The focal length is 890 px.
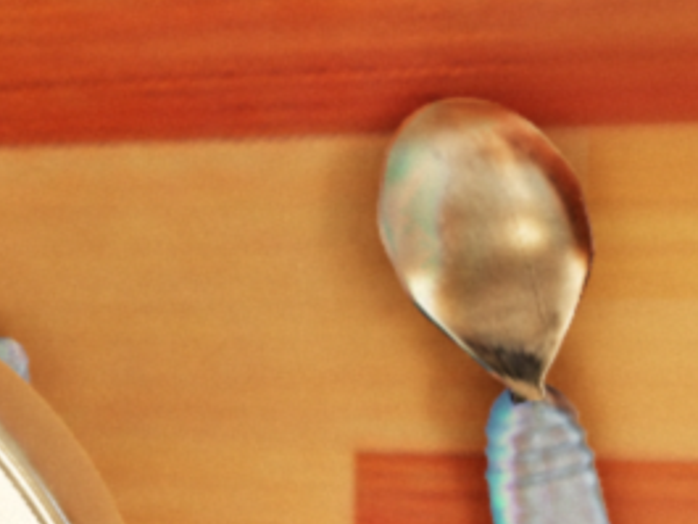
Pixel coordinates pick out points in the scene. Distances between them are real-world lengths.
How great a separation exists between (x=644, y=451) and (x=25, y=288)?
12.0 cm

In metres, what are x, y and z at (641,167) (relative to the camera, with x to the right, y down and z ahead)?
(0.049, -0.016, 0.172)

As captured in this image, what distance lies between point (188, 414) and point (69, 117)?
6.2 centimetres

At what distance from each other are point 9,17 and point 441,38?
0.266 ft

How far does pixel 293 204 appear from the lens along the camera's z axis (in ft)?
0.558

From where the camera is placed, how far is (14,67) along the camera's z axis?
0.168 metres

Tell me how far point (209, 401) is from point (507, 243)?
2.43 inches

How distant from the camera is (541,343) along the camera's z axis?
0.156 meters

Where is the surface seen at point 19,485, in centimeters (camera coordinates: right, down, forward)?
(-3.0, 2.0, 7.6)

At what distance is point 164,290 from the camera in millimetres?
170

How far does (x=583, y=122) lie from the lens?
172 mm

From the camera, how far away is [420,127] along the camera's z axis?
0.162 m

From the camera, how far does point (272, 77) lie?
16.9cm

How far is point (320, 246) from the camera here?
0.170 m

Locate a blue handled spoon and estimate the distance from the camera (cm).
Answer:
(449, 225), 15.5 cm
